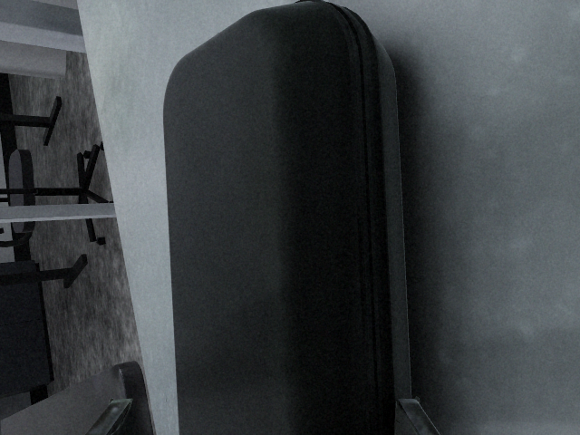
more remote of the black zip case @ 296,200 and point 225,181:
point 225,181
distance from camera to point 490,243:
150 millimetres
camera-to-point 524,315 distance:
143 millimetres
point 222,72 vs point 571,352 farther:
point 222,72
